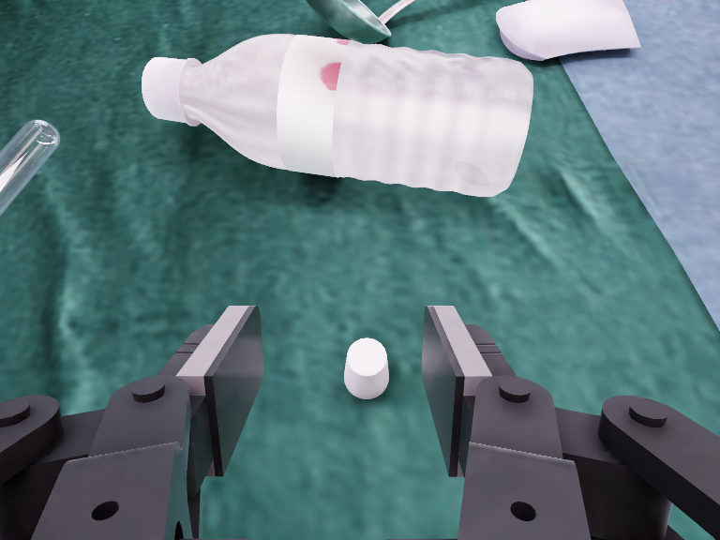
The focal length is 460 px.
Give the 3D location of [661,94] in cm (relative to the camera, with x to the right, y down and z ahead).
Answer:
(19.6, -11.4, 30.1)

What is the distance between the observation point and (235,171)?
0.269 metres

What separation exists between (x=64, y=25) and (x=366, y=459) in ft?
1.219

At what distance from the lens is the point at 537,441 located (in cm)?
6.5

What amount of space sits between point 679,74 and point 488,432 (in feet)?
1.145

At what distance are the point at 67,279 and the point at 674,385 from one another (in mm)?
290

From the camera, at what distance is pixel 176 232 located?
24.8cm

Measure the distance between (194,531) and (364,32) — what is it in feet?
0.963

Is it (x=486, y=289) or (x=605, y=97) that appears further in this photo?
(x=605, y=97)

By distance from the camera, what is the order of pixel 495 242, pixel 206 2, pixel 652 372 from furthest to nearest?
pixel 206 2
pixel 495 242
pixel 652 372

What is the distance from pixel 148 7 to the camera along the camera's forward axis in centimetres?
35.3

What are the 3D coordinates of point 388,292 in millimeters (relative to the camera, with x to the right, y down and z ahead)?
(14, 11, 229)

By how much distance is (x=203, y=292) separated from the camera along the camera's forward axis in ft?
0.753

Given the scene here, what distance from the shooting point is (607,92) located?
30.2 centimetres

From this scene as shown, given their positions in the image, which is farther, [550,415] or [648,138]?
[648,138]

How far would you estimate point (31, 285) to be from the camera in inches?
9.14

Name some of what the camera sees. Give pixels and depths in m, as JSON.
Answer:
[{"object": "clear plastic bottle", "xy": [332, 131], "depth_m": 0.216}, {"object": "white stopper", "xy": [366, 368], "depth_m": 0.181}, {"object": "test tube", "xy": [38, 144], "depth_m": 0.260}]

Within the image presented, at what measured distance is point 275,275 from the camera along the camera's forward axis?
23.4 cm
